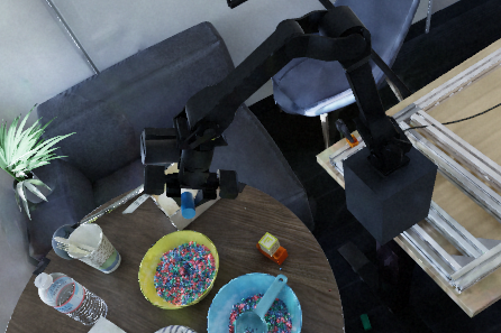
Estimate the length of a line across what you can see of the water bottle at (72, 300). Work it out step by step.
Real size ≈ 6.2 cm
Opposite edges: (65, 313), (81, 286)
Size in pixels = sqrt((81 - 65)^2 + (313 - 286)^2) = 31 px
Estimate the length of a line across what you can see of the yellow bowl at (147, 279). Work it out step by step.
Real size ≈ 16.6 cm
Opposite edges: (178, 230), (178, 308)
Size in pixels = 308 - 230 = 78 px
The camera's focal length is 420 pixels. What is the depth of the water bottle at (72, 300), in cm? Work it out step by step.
Depth = focal length * real size / size in pixels = 420 * 6.2 / 31 = 84.0 cm
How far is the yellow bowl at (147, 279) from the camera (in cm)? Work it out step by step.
Depth = focal length * real size / size in pixels = 420 * 16.6 / 78 = 89.4 cm
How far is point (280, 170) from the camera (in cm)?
184.4
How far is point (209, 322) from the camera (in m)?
0.791
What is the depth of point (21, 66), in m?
1.844
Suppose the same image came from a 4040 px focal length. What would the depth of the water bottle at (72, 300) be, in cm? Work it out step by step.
Depth = focal length * real size / size in pixels = 4040 * 6.2 / 31 = 808.0 cm
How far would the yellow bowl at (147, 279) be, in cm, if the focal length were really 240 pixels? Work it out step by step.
Depth = focal length * real size / size in pixels = 240 * 16.6 / 78 = 51.1 cm
